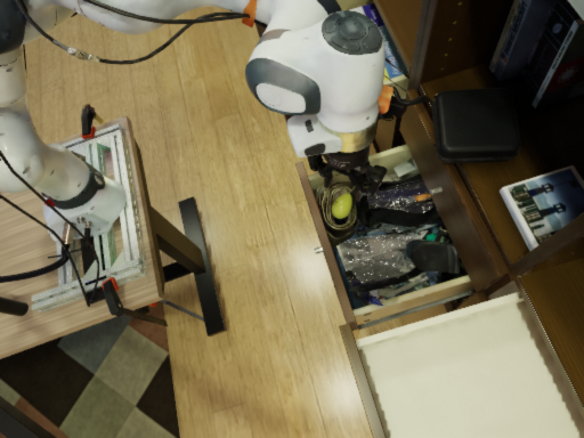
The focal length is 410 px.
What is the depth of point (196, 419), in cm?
158.3
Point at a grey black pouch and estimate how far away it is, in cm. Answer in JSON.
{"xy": [434, 257], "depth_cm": 75.2}
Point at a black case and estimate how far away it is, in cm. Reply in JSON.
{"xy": [459, 118], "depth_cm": 61.3}
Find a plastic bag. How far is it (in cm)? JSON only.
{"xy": [402, 240], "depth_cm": 80.7}
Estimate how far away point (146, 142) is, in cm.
210.7
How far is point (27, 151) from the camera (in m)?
0.745
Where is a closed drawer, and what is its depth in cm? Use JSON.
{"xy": [487, 257], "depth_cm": 59.9}
